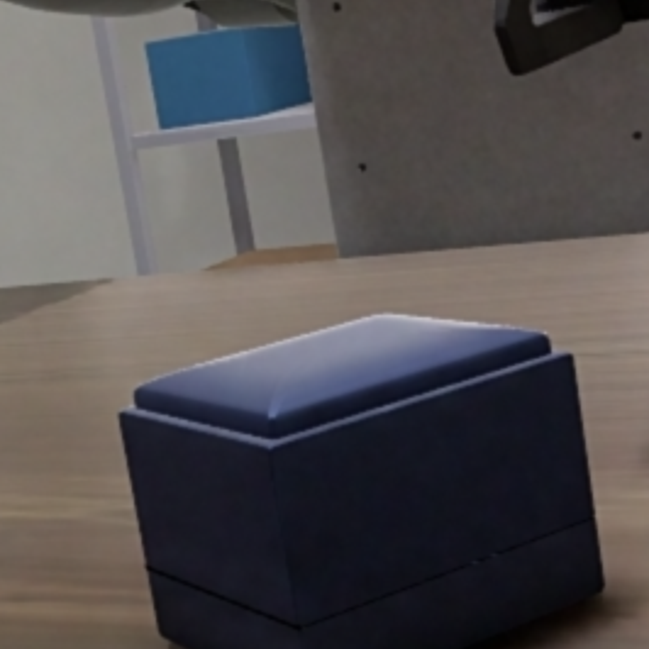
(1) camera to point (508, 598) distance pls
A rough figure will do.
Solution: Roughly 32 centimetres from the viewpoint.
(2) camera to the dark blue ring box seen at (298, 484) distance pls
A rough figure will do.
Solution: Roughly 30 centimetres from the viewpoint.
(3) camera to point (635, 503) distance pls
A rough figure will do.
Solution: Roughly 39 centimetres from the viewpoint.
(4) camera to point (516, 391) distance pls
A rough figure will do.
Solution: Roughly 32 centimetres from the viewpoint.
